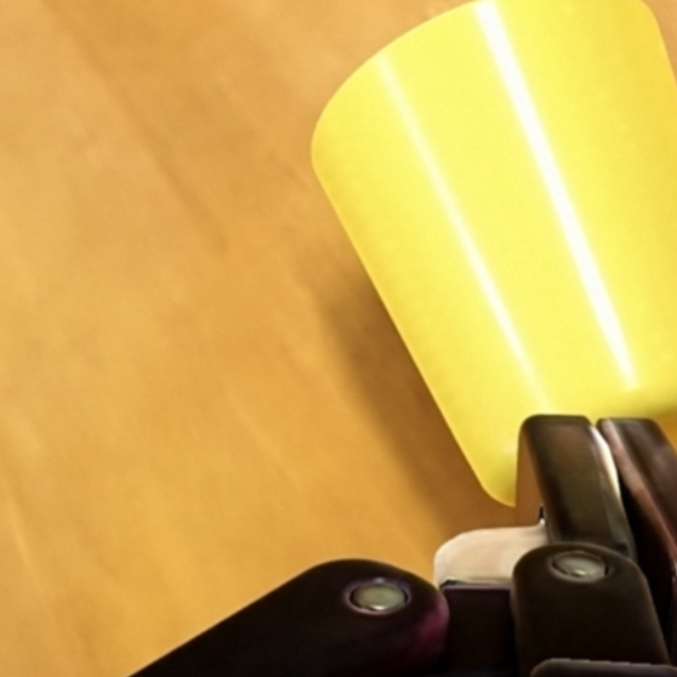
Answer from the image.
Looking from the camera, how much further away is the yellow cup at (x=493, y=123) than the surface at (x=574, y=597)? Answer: approximately 13.8 centimetres
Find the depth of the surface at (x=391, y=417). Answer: approximately 32.1 centimetres
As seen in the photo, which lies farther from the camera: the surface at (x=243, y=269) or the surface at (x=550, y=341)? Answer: the surface at (x=243, y=269)
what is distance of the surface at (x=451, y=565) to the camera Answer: approximately 13.5 centimetres
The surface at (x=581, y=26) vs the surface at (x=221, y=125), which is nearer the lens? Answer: the surface at (x=581, y=26)
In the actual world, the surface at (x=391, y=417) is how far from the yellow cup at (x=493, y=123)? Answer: approximately 8.8 centimetres
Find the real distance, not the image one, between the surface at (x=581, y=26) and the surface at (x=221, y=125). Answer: approximately 13.6 centimetres
